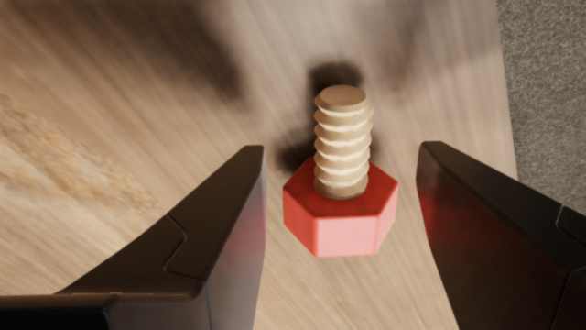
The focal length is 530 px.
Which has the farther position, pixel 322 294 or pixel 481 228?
pixel 322 294

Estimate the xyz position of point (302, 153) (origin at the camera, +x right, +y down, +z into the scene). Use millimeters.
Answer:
(2, -3, 132)

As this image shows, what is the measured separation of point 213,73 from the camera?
0.112m

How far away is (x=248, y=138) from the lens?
128 mm

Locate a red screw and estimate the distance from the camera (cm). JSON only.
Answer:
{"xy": [341, 219], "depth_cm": 11.4}

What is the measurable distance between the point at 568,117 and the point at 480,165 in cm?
125.5

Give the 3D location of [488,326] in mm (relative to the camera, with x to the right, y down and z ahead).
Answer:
(30, 25, 81)

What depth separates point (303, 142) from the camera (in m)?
0.129

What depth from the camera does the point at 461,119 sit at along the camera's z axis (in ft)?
0.413

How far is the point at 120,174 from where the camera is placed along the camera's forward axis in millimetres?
135

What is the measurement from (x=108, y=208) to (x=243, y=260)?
7.8 cm

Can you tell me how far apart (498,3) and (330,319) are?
91.2cm

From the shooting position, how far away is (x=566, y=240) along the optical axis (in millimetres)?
67

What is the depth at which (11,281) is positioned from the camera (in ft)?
0.567

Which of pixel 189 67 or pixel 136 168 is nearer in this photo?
pixel 189 67

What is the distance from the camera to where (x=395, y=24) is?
10.5 centimetres

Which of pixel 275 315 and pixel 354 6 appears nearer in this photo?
pixel 354 6

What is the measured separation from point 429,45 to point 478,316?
0.055 meters
